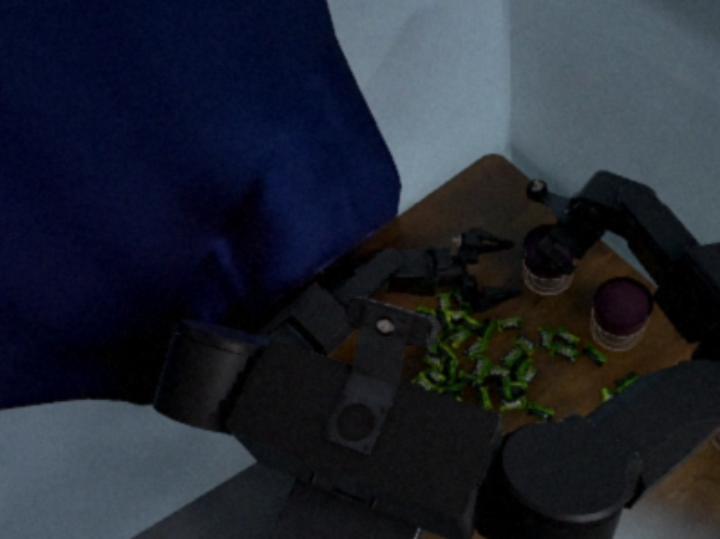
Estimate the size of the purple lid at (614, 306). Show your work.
Physical span ≈ 9.2 cm
Edge pixels: (593, 306), (652, 306)
Span in the image = 652 − 593 = 59 px
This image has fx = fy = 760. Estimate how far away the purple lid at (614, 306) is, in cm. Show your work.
Depth = focal length × physical span ÷ span in the image = 760 × 9.2 ÷ 59 = 118.5 cm
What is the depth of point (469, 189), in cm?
153.5
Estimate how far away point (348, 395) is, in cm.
77.3
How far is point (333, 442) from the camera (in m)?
0.75
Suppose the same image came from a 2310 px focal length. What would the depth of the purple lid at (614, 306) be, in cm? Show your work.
Depth = focal length × physical span ÷ span in the image = 2310 × 9.2 ÷ 59 = 360.2 cm
